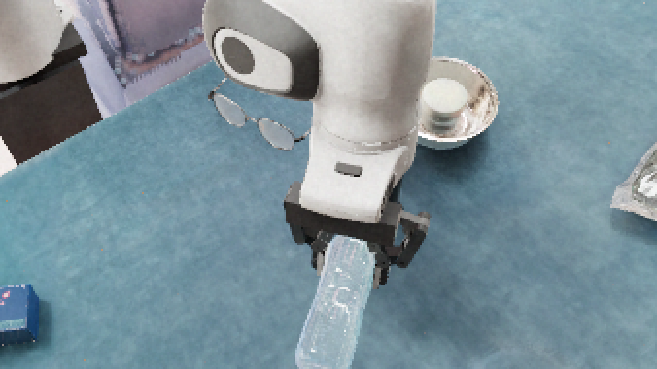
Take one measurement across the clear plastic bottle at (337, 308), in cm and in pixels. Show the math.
Physical size ≈ 5.0 cm
Edge pixels: (313, 301), (363, 316)
Size in pixels = sqrt((363 - 313)^2 + (316 - 301)^2) = 52 px
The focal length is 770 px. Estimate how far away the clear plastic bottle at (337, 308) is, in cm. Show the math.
Distance from the camera = focal length * physical size / size in pixels = 770 * 5.0 / 52 = 74.0 cm
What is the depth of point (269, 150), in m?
0.96
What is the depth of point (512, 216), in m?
0.90
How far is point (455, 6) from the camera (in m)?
1.08
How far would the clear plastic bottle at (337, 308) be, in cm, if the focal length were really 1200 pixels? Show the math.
Distance from the camera = focal length * physical size / size in pixels = 1200 * 5.0 / 52 = 115.4 cm
